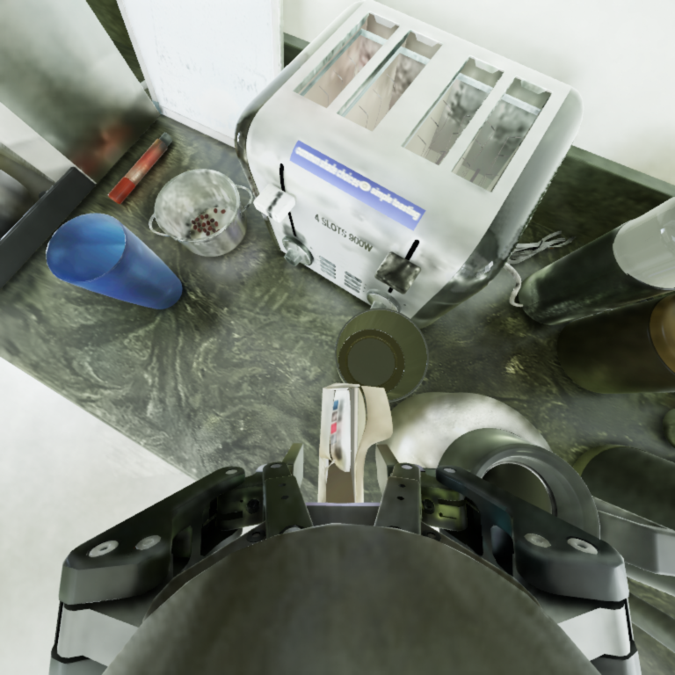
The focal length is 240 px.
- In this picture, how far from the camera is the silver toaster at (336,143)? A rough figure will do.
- 0.20 metres
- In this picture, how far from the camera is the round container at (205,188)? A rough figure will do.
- 0.38 metres
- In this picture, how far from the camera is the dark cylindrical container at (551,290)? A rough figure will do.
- 0.32 metres
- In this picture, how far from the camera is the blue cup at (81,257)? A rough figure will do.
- 0.29 metres
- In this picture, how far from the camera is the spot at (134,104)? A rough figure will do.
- 0.40 metres
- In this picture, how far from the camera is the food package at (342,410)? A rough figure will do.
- 0.17 metres
